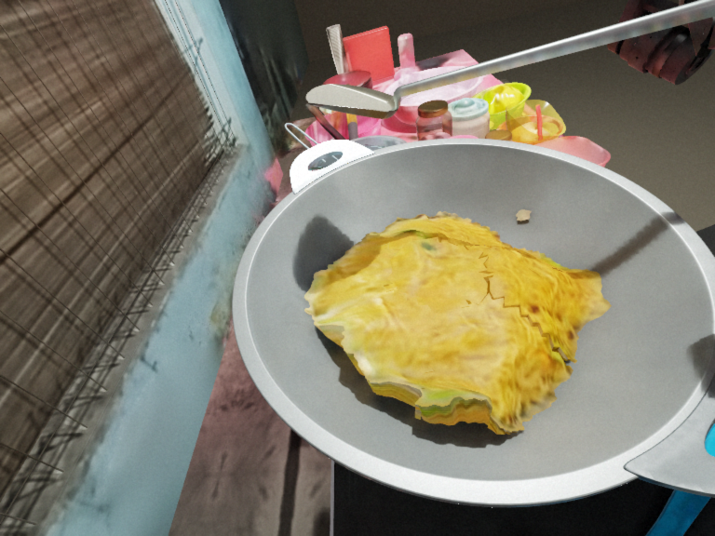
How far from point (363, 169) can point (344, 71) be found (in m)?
1.14

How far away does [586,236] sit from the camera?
0.35 meters

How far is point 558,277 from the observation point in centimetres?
31.0

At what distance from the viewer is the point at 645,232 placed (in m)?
0.31

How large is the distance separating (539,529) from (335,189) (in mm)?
361

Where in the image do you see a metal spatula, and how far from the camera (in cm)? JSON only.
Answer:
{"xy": [361, 100], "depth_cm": 33.7}

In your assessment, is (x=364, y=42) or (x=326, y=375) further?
(x=364, y=42)

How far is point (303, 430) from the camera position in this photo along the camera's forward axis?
0.714 feet

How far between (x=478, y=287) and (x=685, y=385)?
0.14 metres

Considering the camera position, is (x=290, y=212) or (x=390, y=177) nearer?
(x=290, y=212)

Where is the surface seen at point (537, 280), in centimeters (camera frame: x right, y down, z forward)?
(15.2, 1.1, 29.7)

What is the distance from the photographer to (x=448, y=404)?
0.716 feet

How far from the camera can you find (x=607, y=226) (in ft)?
1.10

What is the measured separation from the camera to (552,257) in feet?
1.19

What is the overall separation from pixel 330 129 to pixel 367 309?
0.67 m

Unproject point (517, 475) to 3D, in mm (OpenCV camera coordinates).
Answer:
(86, 112, 190)

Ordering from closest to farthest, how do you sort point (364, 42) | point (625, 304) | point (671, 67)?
point (625, 304) < point (671, 67) < point (364, 42)

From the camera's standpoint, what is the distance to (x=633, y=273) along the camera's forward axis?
11.82 inches
